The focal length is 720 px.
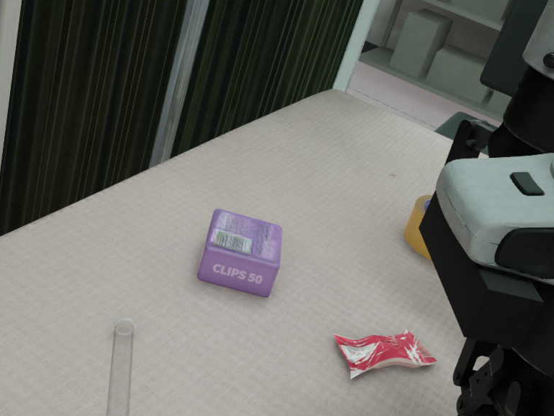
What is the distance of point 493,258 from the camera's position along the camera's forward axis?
30.0cm

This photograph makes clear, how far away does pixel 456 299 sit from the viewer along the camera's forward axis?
0.316 m

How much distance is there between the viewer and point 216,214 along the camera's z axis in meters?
0.664

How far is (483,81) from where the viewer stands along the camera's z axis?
2.219 metres

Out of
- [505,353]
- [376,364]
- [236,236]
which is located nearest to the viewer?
[505,353]

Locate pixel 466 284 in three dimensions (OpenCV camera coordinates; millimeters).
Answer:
(82, 33, 310)

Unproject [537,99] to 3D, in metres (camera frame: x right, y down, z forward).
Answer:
(0.179, -0.075, 0.492)

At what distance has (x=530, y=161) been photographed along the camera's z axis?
341 mm

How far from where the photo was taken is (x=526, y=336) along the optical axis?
1.109 feet

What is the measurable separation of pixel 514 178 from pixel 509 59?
198.3 cm

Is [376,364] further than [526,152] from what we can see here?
Yes

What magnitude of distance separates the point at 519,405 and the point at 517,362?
0.029 m

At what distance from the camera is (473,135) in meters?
0.571

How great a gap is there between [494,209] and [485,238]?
1.4 cm

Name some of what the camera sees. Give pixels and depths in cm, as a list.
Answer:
- purple box [246,249]: 62.6 cm

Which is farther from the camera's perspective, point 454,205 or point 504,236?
point 454,205

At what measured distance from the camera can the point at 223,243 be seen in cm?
62.4

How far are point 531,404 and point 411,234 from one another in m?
0.451
